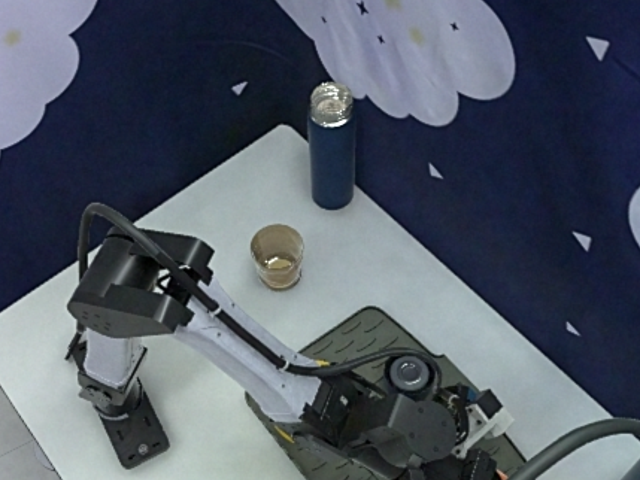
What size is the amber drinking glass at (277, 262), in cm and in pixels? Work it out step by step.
Physical span ~ 9.7 cm
Edges: (277, 223), (277, 291)
Span in pixels = 291 - 223 = 68 px
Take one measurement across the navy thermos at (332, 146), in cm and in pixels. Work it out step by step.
Physical span ~ 6.2 cm
Edges: (309, 146), (354, 146)
Span in pixels = 354 - 309 = 45 px
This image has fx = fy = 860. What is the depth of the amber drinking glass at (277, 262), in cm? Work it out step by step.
Depth = focal length * physical span / span in pixels = 860 * 9.7 / 68 = 122.7 cm
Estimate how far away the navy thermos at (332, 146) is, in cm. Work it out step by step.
Depth = focal length * physical span / span in pixels = 860 * 6.2 / 45 = 118.5 cm
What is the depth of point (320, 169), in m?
1.21
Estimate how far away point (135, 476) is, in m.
1.12
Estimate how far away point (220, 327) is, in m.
0.79
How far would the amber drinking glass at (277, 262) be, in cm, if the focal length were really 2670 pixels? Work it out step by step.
Depth = focal length * physical span / span in pixels = 2670 * 9.7 / 68 = 380.9 cm
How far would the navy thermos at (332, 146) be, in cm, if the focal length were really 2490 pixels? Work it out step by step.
Depth = focal length * physical span / span in pixels = 2490 * 6.2 / 45 = 343.1 cm
